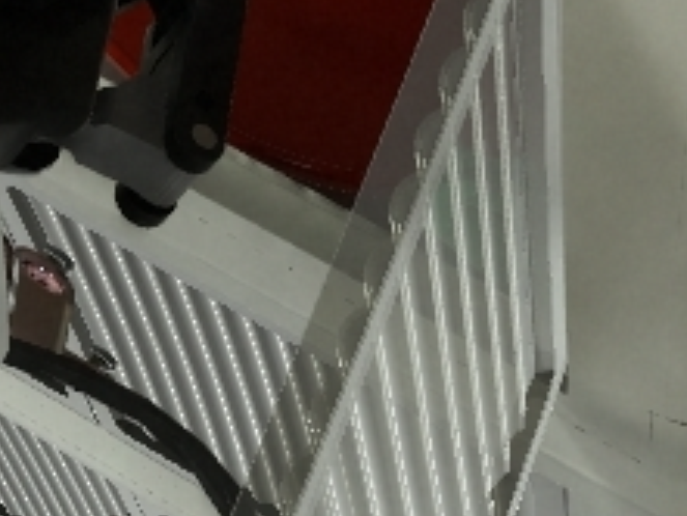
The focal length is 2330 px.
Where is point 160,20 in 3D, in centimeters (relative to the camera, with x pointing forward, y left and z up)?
(48.9, 3.9, 5.0)

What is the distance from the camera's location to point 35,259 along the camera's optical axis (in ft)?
2.292

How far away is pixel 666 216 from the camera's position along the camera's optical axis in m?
0.433

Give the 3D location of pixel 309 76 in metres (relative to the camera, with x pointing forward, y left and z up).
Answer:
(0.609, 0.009, 0.048)

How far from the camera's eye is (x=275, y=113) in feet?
1.959

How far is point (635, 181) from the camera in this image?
429 millimetres

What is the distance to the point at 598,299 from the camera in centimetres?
48.3

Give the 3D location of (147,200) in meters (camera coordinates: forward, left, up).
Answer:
(0.458, 0.039, 0.011)

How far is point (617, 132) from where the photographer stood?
41.7cm

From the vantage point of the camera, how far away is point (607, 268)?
1.535 feet

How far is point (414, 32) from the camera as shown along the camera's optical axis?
2.061ft

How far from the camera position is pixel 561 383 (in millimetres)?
541
